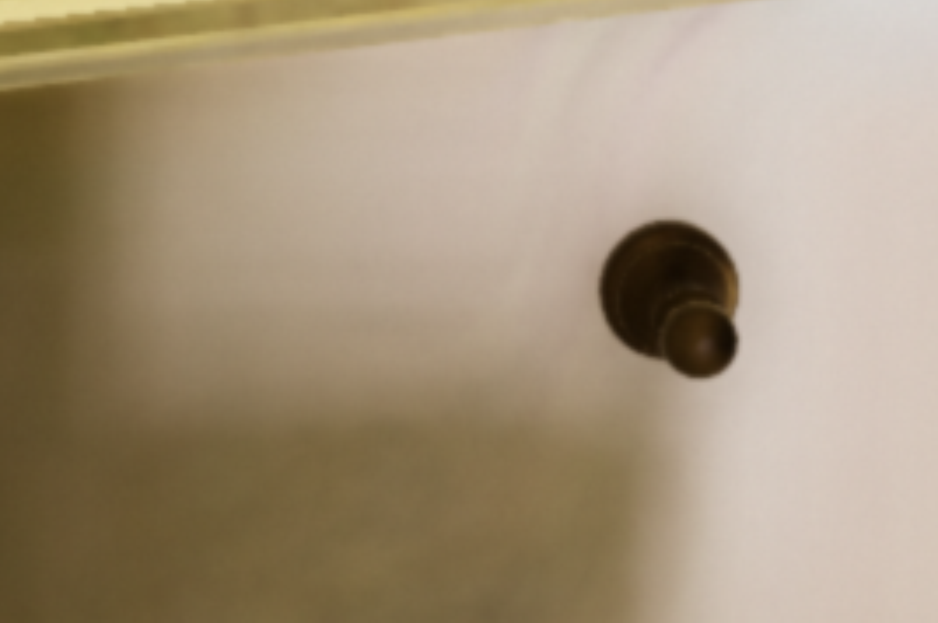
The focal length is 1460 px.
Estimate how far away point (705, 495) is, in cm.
14.9
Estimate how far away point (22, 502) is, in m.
0.144
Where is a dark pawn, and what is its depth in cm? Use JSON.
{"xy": [652, 264], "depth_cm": 13.3}
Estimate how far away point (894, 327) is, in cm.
14.4
